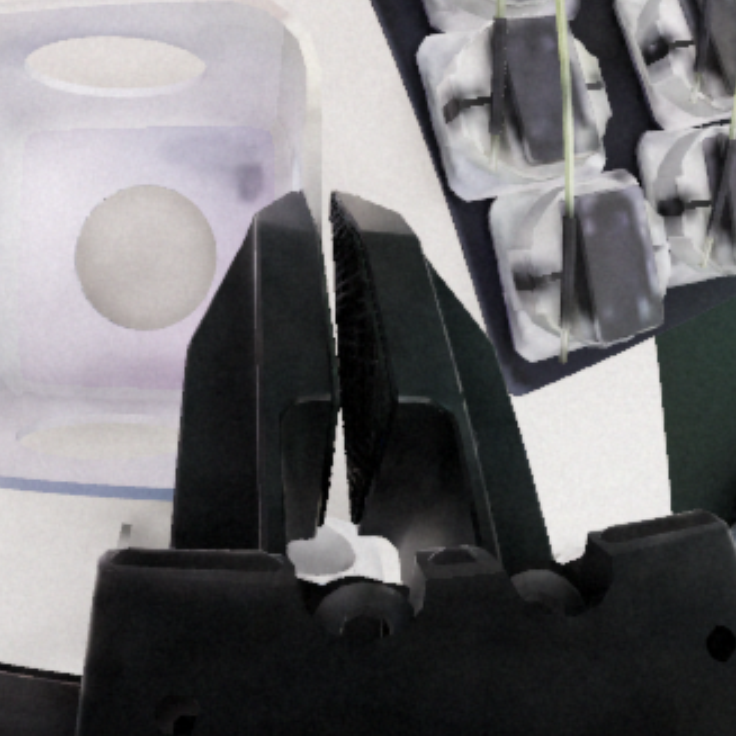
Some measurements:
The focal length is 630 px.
### Checking: how far is point [446, 509] from my camera right now? No need to be exact. Use a full sentence.
Point [446, 509] lies at roughly 6 centimetres from the camera.

### what depth is point [606, 196] at
No need to be exact. Use a full sentence.
Looking through the camera, point [606, 196] is about 15 centimetres away.

### From the camera's point of view, is point [532, 275] or point [250, 250] farther away? Use a full sentence.
In terms of distance to the camera, between point [250, 250] and point [532, 275] the larger belongs to point [532, 275].

### Estimate how far from the lens point [176, 115] is. No need to be exact. Use a full sentence.
Seen from the camera, point [176, 115] lies at a depth of 15 centimetres.

### At what distance from the camera does point [210, 142] appear? No need to be exact. Use a full sentence.
The camera is separated from point [210, 142] by 15 centimetres.

### Give me the range from the camera to point [725, 25]. No need to be exact. Use a full sentence.
Point [725, 25] appears at a camera distance of 15 centimetres.

### How far off is point [446, 509] from point [725, 25]? No need to be exact. Use a full sentence.
From point [725, 25] to point [446, 509] it is 17 centimetres.

